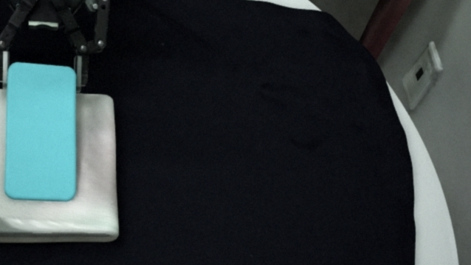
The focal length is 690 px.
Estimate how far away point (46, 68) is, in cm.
71.5
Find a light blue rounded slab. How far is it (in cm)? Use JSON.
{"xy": [33, 127], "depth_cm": 69.8}
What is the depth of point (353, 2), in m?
1.596
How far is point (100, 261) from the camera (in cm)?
69.2
